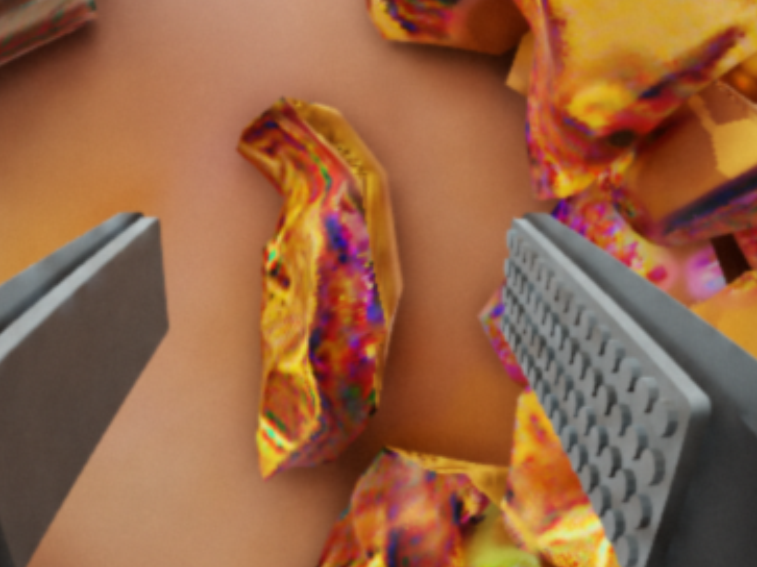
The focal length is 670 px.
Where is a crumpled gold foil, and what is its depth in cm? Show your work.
Position in the image: (326, 353)
Opposite edges: (311, 102), (336, 458)
Size in pixels = √((336 - 311)² + (458 - 102)²) = 357 px
True size ≈ 9.6 cm
Depth = focal length × true size / size in pixels = 670 × 9.6 / 357 = 18.0 cm
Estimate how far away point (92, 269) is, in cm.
7.9
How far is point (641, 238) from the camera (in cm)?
17.4
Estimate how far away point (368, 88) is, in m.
0.192
